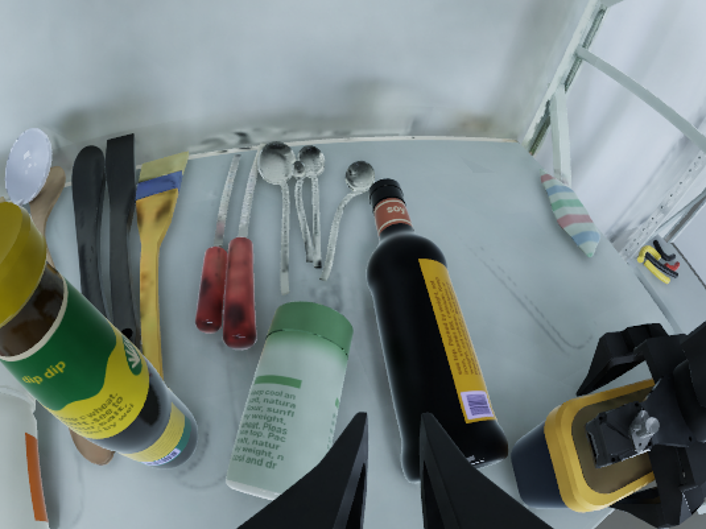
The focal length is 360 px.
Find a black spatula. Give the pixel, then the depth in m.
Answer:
(126,185), 0.313 m

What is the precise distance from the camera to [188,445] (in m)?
0.18

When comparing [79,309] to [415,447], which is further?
[415,447]

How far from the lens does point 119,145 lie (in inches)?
13.55

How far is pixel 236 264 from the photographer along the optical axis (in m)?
0.26

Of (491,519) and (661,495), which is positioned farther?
(661,495)

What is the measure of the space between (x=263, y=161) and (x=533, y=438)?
35.6 cm

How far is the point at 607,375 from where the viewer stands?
229mm

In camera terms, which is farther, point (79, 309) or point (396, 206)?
point (396, 206)

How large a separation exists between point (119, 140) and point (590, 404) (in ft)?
1.68

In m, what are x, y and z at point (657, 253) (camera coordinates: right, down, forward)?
(1.261, -0.057, 1.109)

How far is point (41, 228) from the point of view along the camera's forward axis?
0.27 meters

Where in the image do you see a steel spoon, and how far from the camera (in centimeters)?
(356, 170), 38.6 centimeters

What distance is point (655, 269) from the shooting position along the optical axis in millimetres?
1038

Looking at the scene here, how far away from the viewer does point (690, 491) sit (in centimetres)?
11.9

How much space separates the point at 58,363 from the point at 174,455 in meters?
0.12

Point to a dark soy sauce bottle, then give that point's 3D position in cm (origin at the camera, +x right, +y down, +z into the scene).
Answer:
[429,356], at (4.3, 5.3, 19.7)

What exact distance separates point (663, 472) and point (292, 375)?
23.1 cm

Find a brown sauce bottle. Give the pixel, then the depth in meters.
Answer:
[103,370], 0.099 meters

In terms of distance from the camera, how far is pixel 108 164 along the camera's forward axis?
1.071ft

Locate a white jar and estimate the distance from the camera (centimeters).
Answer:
(17,439), 13.3 centimeters

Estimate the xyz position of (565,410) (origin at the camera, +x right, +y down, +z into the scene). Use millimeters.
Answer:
(119, 83, 166)
